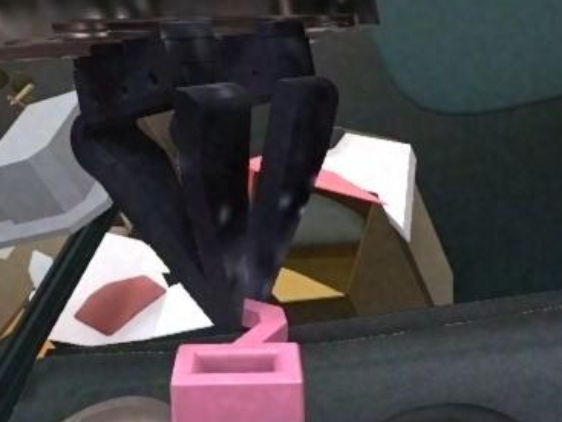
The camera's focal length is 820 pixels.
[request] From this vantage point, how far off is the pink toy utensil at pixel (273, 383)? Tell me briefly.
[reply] Approximately 7.3 inches.
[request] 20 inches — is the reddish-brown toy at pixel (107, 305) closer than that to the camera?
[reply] No.
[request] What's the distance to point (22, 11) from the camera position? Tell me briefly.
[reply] Around 6.8 inches.
